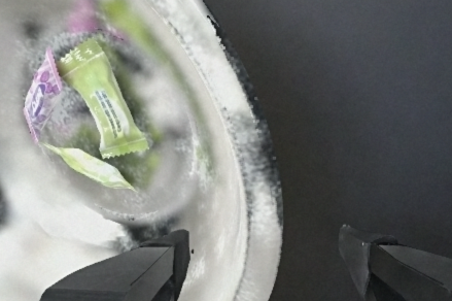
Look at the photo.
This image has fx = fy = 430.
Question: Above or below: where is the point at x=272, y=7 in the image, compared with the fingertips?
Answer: The point at x=272, y=7 appears above the fingertips in the image.

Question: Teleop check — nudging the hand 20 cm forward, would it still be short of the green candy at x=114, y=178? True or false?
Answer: false

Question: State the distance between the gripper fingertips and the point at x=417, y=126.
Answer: The point at x=417, y=126 is 9.3 cm away.

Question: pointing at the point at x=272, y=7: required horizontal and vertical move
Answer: Slide 0.7 cm right and 7.8 cm up.

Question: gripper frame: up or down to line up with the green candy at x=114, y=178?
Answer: In the gripper's frame, pointing straight at the green candy at x=114, y=178 requires the gripper to move down.

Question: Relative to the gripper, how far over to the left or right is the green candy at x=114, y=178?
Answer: 8.0 cm left to line up with the green candy at x=114, y=178.

